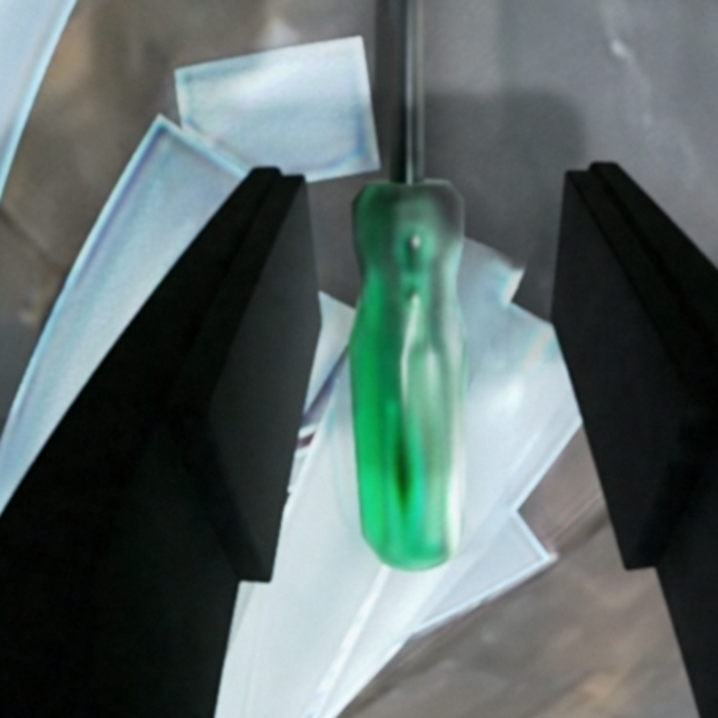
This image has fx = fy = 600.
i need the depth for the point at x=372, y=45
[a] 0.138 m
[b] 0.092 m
b
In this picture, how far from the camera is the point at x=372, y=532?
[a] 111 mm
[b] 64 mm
a
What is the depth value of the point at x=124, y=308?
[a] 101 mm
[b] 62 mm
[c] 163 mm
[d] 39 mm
a
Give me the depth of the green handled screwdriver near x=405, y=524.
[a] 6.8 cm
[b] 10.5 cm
b
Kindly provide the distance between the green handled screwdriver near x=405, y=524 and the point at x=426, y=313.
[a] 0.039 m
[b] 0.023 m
a
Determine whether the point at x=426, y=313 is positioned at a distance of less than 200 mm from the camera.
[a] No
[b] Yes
b
